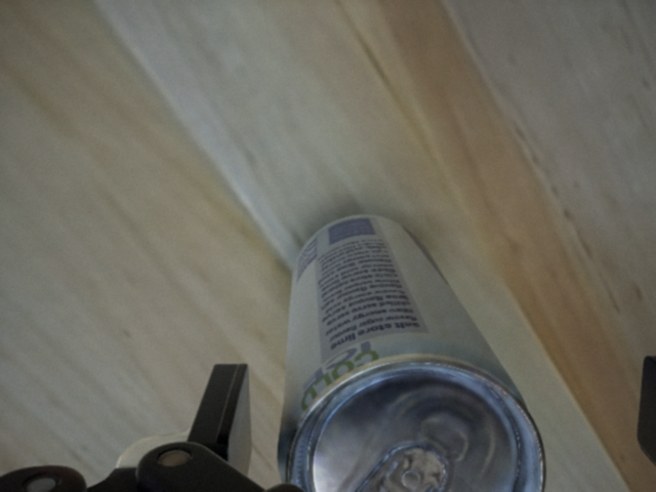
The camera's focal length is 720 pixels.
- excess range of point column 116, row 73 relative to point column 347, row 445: 9.3 cm.
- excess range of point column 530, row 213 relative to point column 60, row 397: 4.4 cm.
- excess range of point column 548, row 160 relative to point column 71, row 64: 6.3 cm.
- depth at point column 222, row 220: 25.3 cm.
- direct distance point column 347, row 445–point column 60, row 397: 14.7 cm.
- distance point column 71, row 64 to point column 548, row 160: 18.2 cm.
